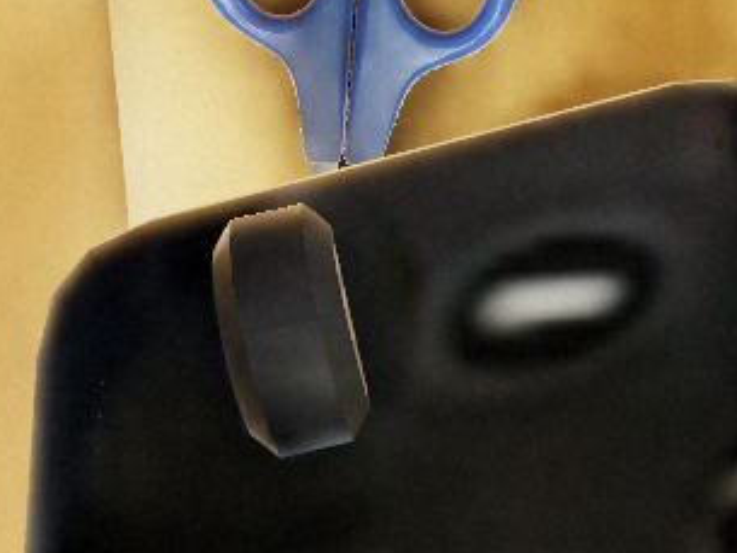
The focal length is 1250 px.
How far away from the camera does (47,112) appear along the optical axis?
201 mm

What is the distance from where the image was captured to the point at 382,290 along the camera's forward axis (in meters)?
0.103

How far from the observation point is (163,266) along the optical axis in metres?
0.105

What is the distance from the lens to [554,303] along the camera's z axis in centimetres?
10.2

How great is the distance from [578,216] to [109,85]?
0.451 feet

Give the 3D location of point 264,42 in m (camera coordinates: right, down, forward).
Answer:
(-0.018, -0.040, 0.212)

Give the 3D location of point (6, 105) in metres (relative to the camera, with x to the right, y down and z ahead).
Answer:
(-0.054, -0.026, 0.189)

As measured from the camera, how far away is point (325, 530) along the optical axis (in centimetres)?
10.2

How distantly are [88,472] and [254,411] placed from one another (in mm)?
15

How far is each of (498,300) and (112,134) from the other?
13.7 centimetres

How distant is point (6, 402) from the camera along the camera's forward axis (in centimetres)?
19.9

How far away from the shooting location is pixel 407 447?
4.01 inches

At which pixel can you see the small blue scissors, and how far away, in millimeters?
(387,68), 212 millimeters

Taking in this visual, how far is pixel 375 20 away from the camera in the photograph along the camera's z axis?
0.685ft
